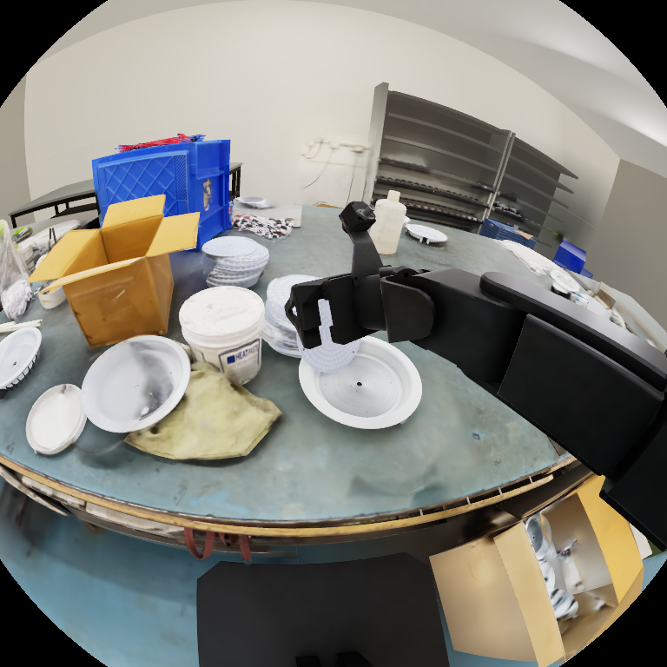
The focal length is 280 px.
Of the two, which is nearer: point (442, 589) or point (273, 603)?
point (273, 603)

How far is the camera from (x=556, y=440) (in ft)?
0.43

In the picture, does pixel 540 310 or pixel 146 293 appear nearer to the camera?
pixel 540 310

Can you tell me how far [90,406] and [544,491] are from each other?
789mm

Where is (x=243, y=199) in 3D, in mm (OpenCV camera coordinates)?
(-384, -573, 1049)

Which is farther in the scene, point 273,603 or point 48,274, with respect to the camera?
point 273,603

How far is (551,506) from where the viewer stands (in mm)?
655

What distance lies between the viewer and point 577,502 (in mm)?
554

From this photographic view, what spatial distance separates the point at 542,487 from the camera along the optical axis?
0.38 metres

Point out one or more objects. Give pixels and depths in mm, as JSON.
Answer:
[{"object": "led disc", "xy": [228, 248], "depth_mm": 485}, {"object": "open cardboard box", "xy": [122, 257], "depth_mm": 450}, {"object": "white round led housing", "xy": [379, 379], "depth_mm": 391}, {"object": "white bucket lid", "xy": [49, 415], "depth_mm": 231}, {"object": "white paste bucket", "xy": [214, 312], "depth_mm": 312}]

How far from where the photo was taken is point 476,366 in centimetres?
18.0

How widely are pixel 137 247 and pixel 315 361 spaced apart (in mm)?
436

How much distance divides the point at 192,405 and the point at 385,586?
2.160 ft

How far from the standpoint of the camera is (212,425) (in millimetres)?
286

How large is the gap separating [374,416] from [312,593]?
0.55 metres

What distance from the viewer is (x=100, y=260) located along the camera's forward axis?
0.40 metres

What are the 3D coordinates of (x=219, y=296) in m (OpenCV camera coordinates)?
(-0.147, -0.048, 0.335)

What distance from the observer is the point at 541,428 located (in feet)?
0.46
